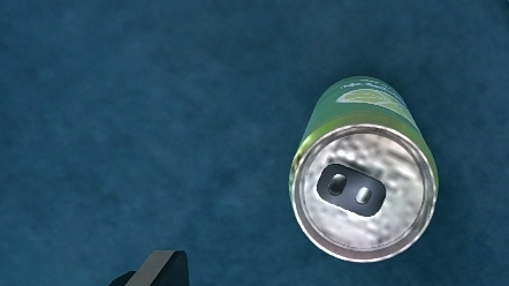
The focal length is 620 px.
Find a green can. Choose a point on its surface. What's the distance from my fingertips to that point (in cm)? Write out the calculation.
Where the fingertips would meet: at (365, 277), depth ≈ 15.5 cm
Green can: at (381, 198), depth ≈ 22.5 cm
Forward = object depth - fingertip depth = 22.5 - 15.5 = 7.0 cm
Right of the fingertips ≈ 0.8 cm
Down from the fingertips ≈ -1.7 cm
Total distance = sqrt(forward^2 + right^2 + down^2) = sqrt(7.0^2 + 0.8^2 + (-1.7)^2) = 7.2 cm
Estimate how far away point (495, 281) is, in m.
0.387
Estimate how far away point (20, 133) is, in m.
0.366
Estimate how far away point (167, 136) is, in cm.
36.5
